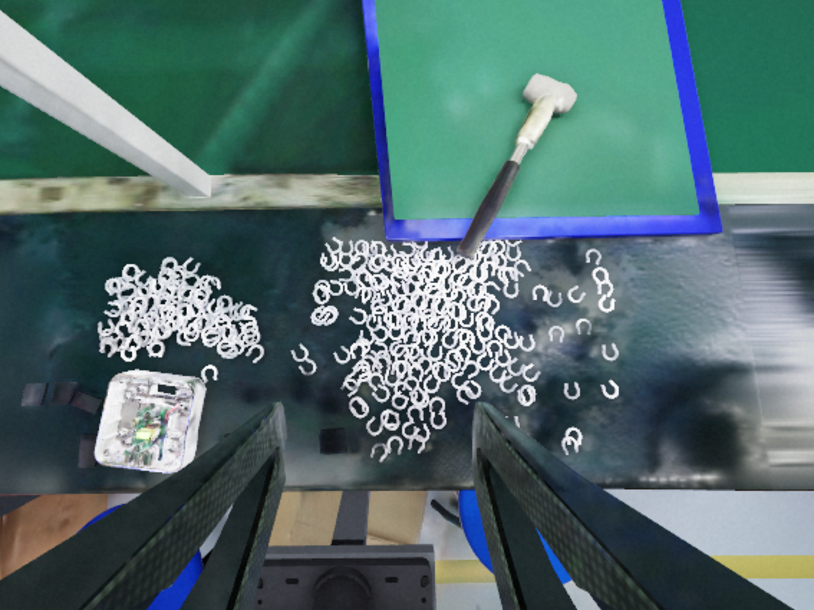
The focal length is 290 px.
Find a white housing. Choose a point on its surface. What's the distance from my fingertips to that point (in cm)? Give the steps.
Where the fingertips would meet: pixel (376, 422), depth: about 9.0 cm
White housing: pixel (147, 434), depth: about 33.0 cm
Forward = object depth - fingertip depth = 33.0 - 9.0 = 24.0 cm
Right of the fingertips: about -26.3 cm
Down from the fingertips: about 13.3 cm
Distance = sqrt(forward^2 + right^2 + down^2) = sqrt(24.0^2 + (-26.3)^2 + 13.3^2) = 38.0 cm
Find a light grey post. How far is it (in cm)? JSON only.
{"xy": [27, 71], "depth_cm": 18.8}
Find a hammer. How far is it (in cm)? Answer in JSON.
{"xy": [551, 99], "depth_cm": 36.0}
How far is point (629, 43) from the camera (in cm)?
39.7
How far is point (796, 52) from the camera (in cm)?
41.8
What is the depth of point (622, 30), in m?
0.399
